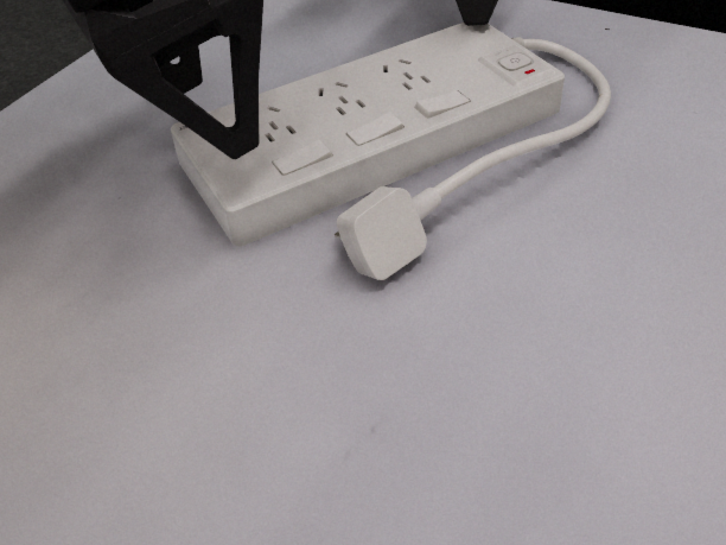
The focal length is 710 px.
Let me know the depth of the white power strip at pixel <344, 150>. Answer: about 36.9 cm
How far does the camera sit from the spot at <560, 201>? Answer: about 37.1 cm
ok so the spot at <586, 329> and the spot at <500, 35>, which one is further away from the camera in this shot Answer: the spot at <500, 35>
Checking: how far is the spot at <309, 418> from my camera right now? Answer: about 28.9 cm
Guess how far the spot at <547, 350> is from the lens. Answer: about 30.6 cm
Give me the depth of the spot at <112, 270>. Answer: about 35.3 cm
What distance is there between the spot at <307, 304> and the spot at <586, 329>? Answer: about 12.6 cm
